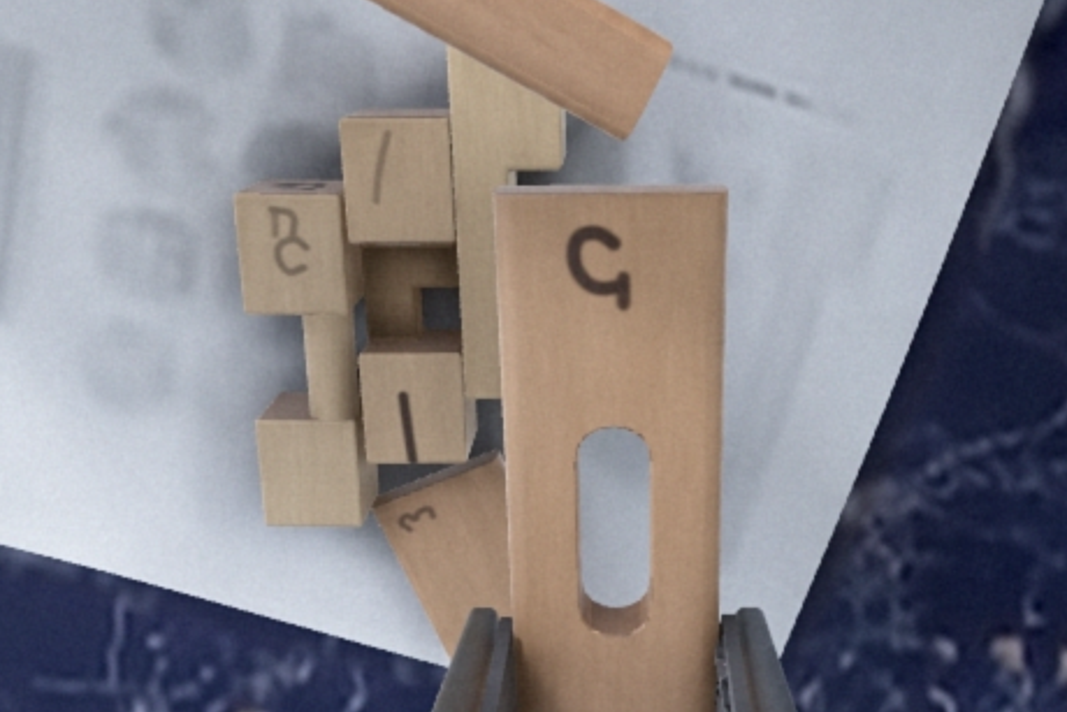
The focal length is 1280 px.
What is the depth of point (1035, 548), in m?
0.280
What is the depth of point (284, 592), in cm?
28.0
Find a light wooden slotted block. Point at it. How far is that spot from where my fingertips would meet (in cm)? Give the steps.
Where the fingertips would meet: pixel (616, 686), depth ~ 18.9 cm
Light wooden slotted block: pixel (567, 295), depth ~ 16.0 cm
Forward = object depth - fingertip depth = 16.0 - 18.9 = -2.9 cm
Right of the fingertips ~ -0.6 cm
Down from the fingertips ~ -5.3 cm
Distance = sqrt(forward**2 + right**2 + down**2) = sqrt((-2.9)**2 + (-0.6)**2 + (-5.3)**2) = 6.1 cm
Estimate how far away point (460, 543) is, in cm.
26.6
